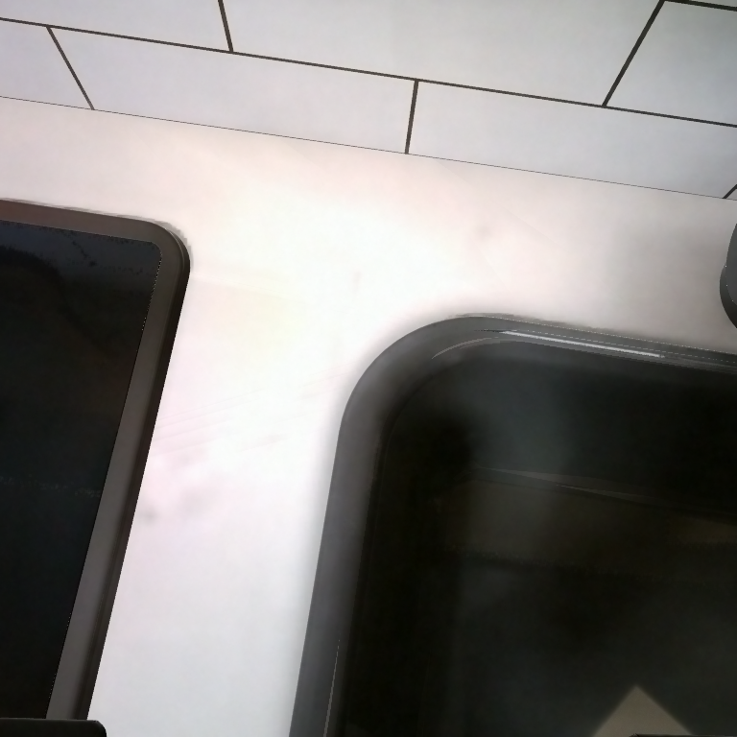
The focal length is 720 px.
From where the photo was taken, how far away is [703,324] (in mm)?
209

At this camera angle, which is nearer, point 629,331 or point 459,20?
point 459,20

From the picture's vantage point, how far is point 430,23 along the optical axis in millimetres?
168

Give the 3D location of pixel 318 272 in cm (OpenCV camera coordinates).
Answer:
(-1.5, -2.8, 21.1)

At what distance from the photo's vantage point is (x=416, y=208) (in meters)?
0.22

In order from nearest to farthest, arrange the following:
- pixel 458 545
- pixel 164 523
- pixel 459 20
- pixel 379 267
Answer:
1. pixel 459 20
2. pixel 164 523
3. pixel 379 267
4. pixel 458 545

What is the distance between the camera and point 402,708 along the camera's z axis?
0.23 meters

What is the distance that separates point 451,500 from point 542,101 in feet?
0.44

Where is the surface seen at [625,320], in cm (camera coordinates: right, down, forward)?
(7.5, -1.4, 20.9)

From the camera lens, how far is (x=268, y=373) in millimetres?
202

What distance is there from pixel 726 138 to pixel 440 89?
78 millimetres

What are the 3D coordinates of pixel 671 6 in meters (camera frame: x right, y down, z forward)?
(0.065, -0.077, 0.153)

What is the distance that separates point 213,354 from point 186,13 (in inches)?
3.44

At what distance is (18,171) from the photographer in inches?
8.55

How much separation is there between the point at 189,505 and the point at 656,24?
0.531ft

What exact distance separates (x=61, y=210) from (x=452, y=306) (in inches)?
4.62

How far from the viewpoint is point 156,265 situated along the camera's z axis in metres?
0.21

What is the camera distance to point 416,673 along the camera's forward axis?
23.6cm

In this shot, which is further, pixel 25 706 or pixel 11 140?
pixel 11 140

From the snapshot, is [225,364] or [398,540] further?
[398,540]

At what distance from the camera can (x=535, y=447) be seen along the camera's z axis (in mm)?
251

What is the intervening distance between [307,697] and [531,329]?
0.11 meters

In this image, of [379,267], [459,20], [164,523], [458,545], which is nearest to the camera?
[459,20]
